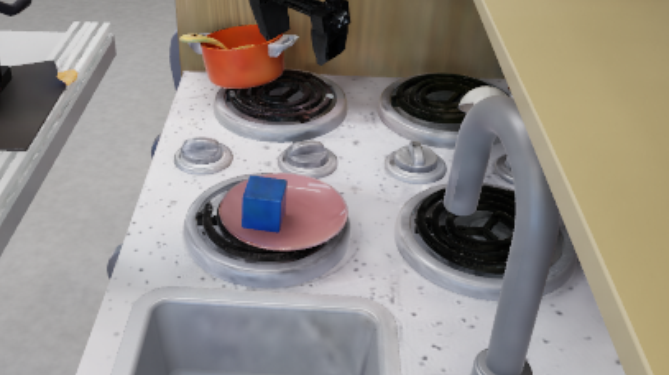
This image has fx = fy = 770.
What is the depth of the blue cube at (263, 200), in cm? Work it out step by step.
Physical size: about 4.0 cm
Endpoints: (260, 229), (267, 177)
Apparent size = sqrt((267 - 260)^2 + (229 - 177)^2) = 52 px
Distance = focal length * physical size / apparent size = 770 * 4.0 / 52 = 59.2 cm
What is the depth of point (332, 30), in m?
0.574
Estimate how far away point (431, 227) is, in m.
0.593
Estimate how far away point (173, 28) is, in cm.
247.5
